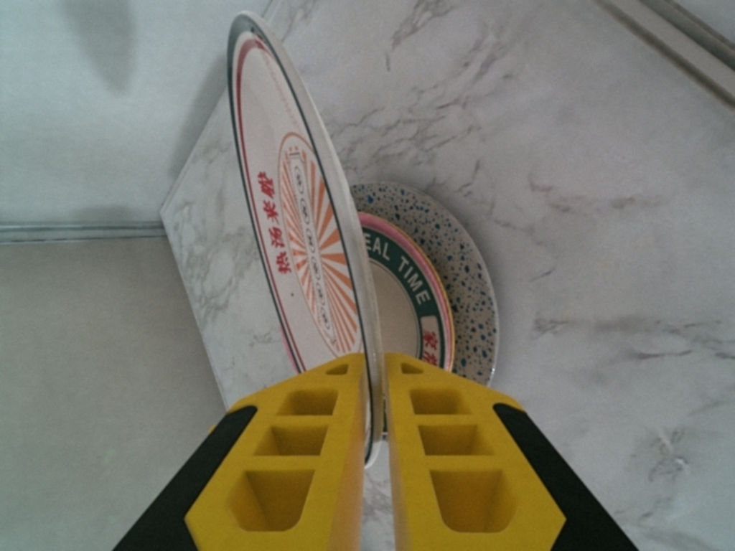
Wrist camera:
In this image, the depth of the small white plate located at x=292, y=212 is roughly 17.2 cm.
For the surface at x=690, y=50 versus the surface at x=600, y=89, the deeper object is the surface at x=600, y=89.
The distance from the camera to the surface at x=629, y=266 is 21.4 cm.
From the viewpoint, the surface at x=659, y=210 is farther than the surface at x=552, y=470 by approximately 15.3 cm.
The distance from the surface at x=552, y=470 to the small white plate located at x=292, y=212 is 15.3 cm.
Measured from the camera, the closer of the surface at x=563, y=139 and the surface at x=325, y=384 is the surface at x=325, y=384.
